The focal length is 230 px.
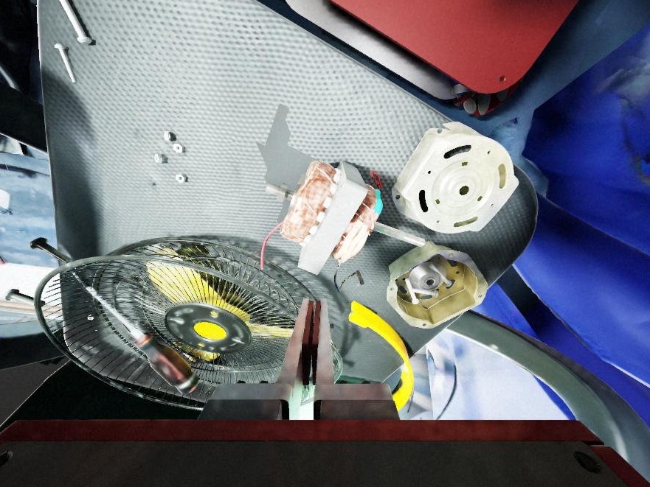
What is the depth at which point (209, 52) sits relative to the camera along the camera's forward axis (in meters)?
0.174

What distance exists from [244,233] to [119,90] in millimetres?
158

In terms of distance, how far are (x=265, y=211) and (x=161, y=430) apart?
19.6cm

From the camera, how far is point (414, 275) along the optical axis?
0.273 metres

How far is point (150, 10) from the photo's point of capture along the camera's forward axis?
16.2 centimetres

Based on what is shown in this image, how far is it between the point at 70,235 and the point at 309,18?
627mm

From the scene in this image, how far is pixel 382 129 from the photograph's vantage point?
20.0 centimetres

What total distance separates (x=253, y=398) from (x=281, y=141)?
0.194 metres

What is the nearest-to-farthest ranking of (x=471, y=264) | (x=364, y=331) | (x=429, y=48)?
(x=471, y=264) < (x=364, y=331) < (x=429, y=48)

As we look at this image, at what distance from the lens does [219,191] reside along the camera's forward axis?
0.233 metres

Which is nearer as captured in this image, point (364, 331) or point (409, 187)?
point (409, 187)

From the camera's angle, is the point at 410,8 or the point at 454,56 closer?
the point at 410,8

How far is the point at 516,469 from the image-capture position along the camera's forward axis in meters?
0.057

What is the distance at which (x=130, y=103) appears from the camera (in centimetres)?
19.3

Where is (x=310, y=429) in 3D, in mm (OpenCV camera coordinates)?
(-4, 49, 67)

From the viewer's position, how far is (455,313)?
0.273m

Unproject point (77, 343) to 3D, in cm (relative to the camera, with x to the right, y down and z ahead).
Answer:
(-35.8, 14.2, 35.6)

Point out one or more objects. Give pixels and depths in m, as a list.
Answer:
- wire fan guard [217,245]: 0.210 m
- metal housing [421,276]: 0.267 m
- fan component [235,327]: 0.287 m
- yellow curved band [360,318]: 0.285 m
- grey stator [342,204]: 0.155 m
